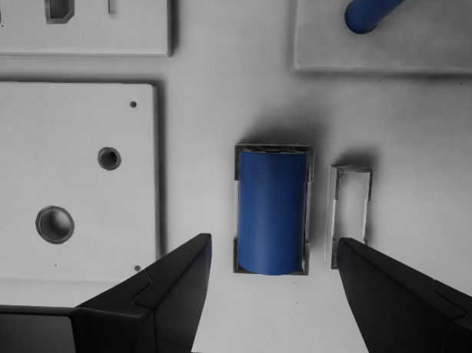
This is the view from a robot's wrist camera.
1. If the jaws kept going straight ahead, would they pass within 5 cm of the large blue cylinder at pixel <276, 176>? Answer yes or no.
yes
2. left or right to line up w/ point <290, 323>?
right
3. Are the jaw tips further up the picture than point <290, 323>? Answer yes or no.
yes
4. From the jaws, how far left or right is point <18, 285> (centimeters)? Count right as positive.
-14.8
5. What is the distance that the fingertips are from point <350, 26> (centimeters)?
11.0
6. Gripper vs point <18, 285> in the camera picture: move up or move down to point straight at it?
down
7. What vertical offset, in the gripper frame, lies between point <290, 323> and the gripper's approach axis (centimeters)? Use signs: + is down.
+7.8
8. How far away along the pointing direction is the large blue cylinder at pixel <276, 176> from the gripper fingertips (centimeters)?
3.0
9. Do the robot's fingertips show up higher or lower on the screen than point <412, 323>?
higher
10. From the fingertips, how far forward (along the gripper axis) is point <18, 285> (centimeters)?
5.3
